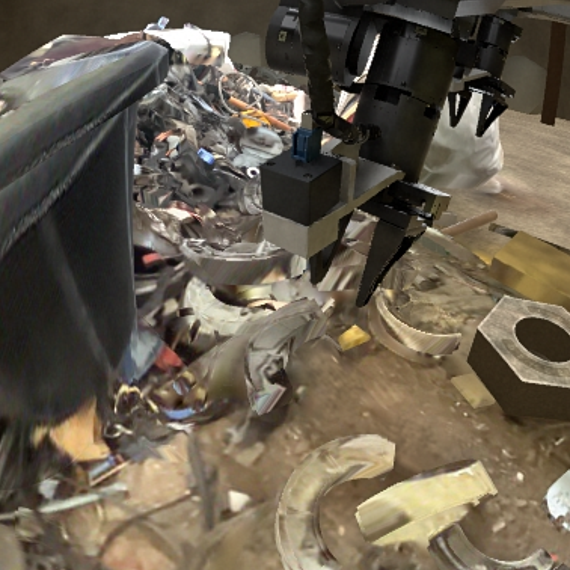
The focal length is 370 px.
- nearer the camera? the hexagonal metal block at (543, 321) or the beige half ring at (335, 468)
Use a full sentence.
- Between the hexagonal metal block at (543, 321) and the beige half ring at (335, 468), the one more in the foreground is the beige half ring.
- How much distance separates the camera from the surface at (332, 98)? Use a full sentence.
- From the viewpoint of this photo, the surface at (332, 98) is 13.9 centimetres away.
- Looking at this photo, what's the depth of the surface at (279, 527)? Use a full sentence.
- From the viewpoint of this photo, the surface at (279, 527) is 18.2 centimetres away.
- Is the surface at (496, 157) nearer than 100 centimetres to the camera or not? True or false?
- True.
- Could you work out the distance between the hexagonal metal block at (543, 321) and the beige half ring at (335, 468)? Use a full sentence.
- In the real scene, the hexagonal metal block at (543, 321) and the beige half ring at (335, 468) are separated by 27.5 centimetres, point to point.
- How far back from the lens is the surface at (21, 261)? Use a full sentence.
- From the lens, the surface at (21, 261) is about 13.1 centimetres away.
